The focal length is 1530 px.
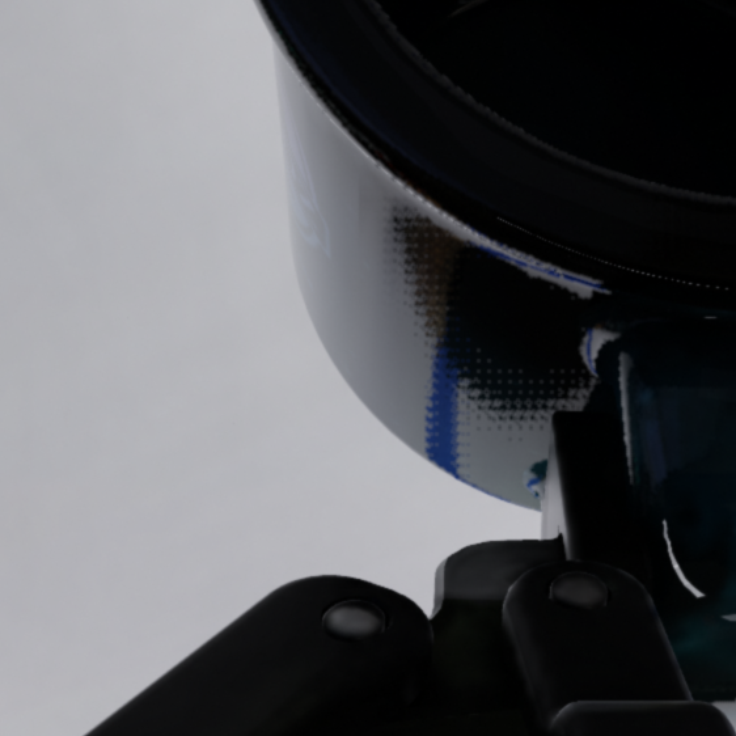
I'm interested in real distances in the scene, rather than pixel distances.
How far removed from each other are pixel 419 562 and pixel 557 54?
12.5 cm

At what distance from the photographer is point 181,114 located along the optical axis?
285 millimetres

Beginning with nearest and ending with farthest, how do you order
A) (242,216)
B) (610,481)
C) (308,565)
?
1. (610,481)
2. (242,216)
3. (308,565)

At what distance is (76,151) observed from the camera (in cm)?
29.2

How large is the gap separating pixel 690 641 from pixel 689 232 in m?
0.039

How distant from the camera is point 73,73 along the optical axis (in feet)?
0.936

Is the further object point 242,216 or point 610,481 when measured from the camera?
point 242,216

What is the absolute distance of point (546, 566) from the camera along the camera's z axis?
0.417 feet

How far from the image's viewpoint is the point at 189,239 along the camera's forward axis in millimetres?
296

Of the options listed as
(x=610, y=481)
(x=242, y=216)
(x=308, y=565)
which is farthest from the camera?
(x=308, y=565)

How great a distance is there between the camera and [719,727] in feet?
0.326

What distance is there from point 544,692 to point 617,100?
0.138 m

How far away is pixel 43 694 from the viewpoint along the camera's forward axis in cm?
34.9

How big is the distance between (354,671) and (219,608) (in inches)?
8.76

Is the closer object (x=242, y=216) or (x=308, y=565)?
(x=242, y=216)

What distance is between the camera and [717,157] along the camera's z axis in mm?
226

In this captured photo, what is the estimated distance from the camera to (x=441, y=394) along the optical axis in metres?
0.191

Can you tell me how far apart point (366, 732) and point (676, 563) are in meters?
0.038

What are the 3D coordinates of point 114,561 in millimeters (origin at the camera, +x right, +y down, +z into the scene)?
(-54, 41, 330)

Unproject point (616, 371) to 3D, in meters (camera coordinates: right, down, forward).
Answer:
(0.024, 0.000, 0.147)

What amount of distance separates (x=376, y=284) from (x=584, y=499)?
4.4 cm

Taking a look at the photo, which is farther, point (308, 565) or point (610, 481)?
point (308, 565)

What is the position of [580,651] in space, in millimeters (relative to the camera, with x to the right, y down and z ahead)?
(16, 21, 115)
